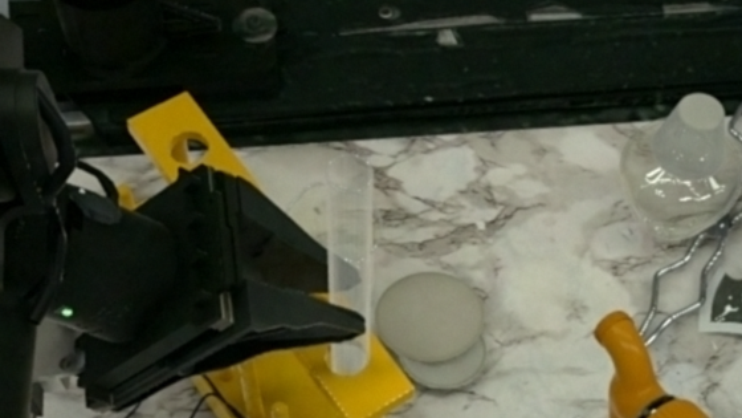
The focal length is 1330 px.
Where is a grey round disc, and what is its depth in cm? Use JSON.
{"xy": [429, 311], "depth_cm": 80.1}
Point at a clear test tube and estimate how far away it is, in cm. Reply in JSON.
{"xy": [354, 171], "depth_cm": 56.1}
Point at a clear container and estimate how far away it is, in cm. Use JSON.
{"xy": [649, 205], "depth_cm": 80.9}
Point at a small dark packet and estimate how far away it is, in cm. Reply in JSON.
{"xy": [738, 301], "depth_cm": 82.5}
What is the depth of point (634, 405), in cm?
65.6
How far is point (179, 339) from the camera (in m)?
0.570
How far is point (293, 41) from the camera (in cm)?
90.1
